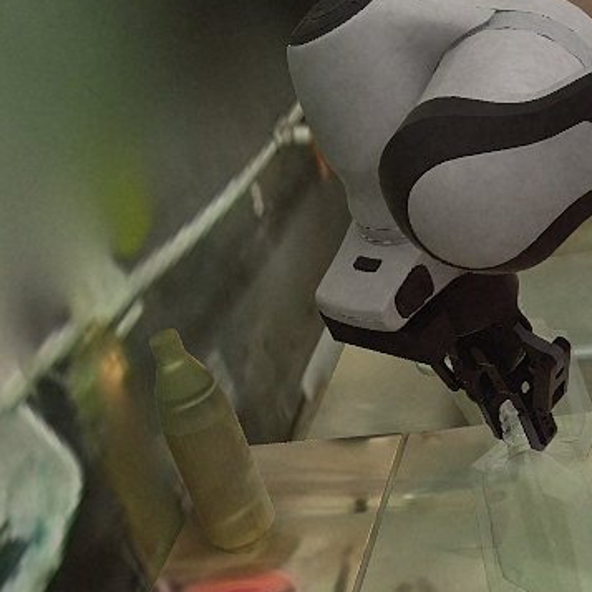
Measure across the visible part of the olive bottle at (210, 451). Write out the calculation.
Physical span ≈ 7.0 cm
Opposite edges: (177, 466), (245, 437)
Apparent span = √((245 − 177)² + (466 − 437)²) = 74 px
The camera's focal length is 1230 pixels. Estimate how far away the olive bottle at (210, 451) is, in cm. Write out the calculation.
Depth = focal length × physical span ÷ apparent span = 1230 × 7.0 ÷ 74 = 116.4 cm
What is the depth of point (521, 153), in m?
0.579
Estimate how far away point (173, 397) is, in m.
1.147
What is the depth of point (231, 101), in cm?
161.1
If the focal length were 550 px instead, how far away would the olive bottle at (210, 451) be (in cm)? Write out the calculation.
Depth = focal length × physical span ÷ apparent span = 550 × 7.0 ÷ 74 = 52.0 cm
